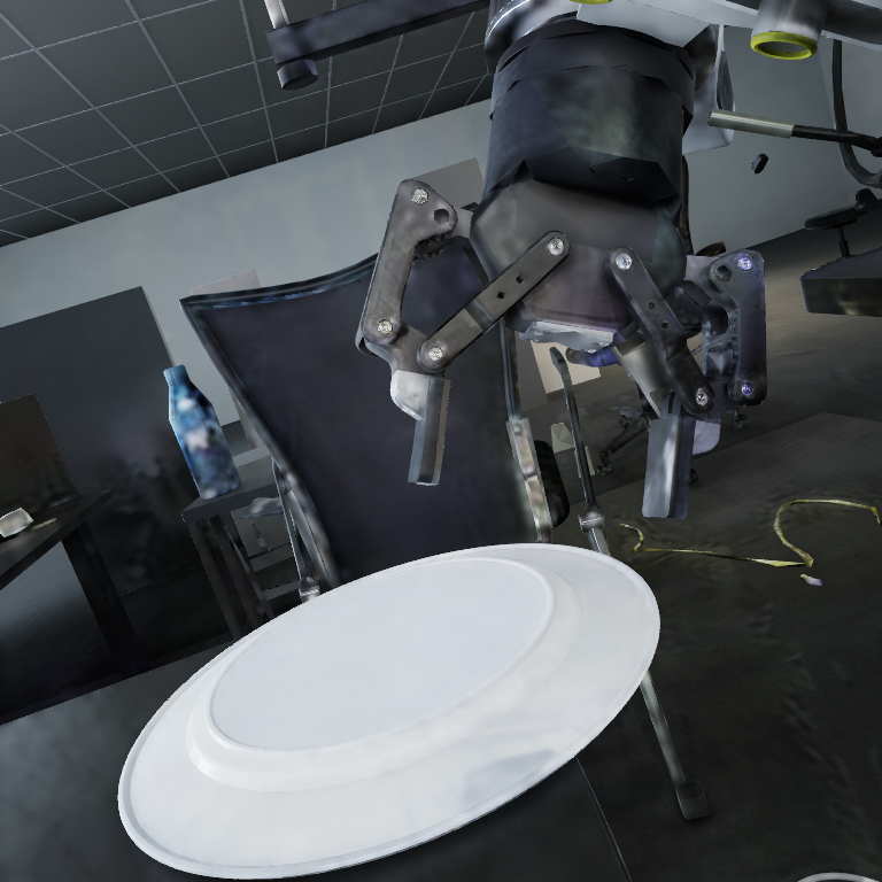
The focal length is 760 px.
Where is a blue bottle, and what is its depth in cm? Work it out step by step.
Location: (188, 399)
Edges: (173, 367), (223, 494)
Apparent span = √((223 - 173)² + (494 - 367)²) = 136 px
True span ≈ 37.8 cm
Depth = focal length × true span / apparent span = 760 × 37.8 / 136 = 211.2 cm
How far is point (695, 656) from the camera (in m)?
1.496
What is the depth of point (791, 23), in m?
0.214
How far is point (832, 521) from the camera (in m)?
1.859
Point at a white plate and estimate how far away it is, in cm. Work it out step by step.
Location: (343, 694)
Edges: (124, 825), (654, 598)
Apparent span = √((654 - 124)² + (825 - 598)²) = 577 px
True span ≈ 17.8 cm
Depth = focal length × true span / apparent span = 760 × 17.8 / 577 = 23.4 cm
